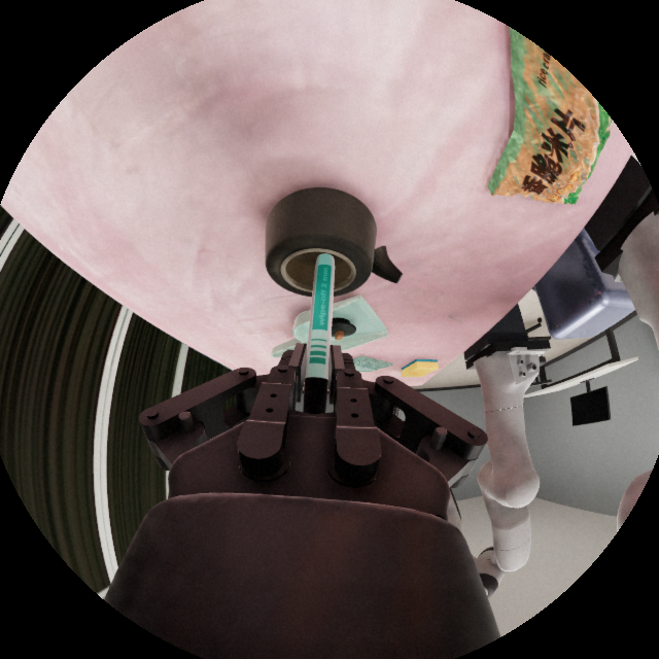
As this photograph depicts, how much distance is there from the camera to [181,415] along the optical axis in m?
0.07

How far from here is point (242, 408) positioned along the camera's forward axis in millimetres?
107

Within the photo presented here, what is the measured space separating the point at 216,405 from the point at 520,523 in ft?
2.33

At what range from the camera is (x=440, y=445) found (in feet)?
0.24

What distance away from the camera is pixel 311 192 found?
15.9 centimetres

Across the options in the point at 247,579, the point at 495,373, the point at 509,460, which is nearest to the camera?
the point at 247,579

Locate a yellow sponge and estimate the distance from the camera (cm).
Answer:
(419, 365), 59.0 cm

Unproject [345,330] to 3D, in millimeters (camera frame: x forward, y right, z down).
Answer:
(385, 25, 1)

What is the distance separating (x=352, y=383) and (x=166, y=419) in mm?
78

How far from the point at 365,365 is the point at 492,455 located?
1.344 ft

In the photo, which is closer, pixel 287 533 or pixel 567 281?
pixel 287 533

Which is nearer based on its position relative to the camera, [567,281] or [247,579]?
[247,579]

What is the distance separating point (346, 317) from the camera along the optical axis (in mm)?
383

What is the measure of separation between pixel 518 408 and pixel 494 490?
206 millimetres

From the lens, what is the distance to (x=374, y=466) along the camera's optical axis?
5.4 centimetres

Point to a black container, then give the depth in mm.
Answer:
(300,219), 154 mm

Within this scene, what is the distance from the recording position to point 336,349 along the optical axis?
14.7 centimetres

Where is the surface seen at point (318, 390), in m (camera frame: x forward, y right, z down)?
(0.151, -0.007, 0.039)

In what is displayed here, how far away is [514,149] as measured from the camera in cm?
10.1
